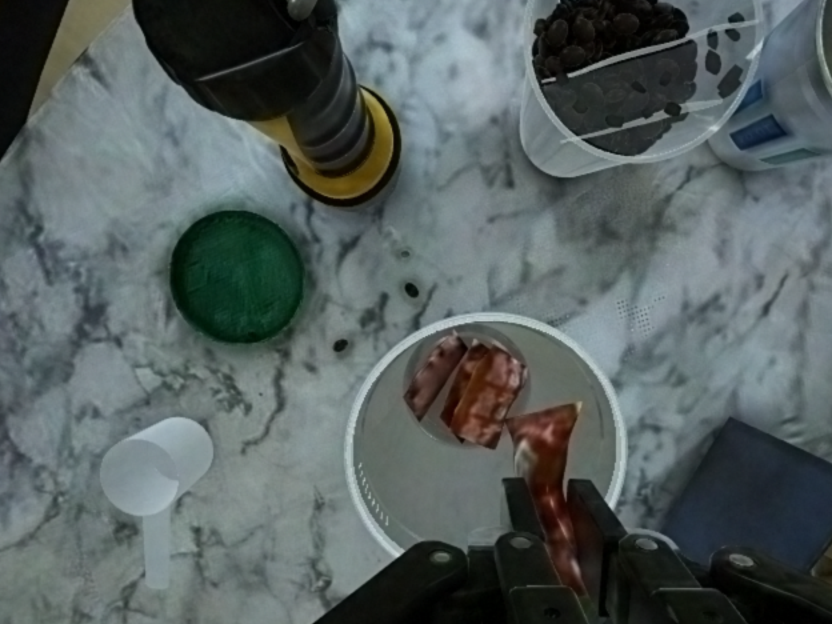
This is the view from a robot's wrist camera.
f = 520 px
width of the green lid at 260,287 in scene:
3.5 inches
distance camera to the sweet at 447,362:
13.1 inches
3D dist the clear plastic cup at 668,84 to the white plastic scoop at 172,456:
12.3 inches
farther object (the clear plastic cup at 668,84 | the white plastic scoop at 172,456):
the white plastic scoop
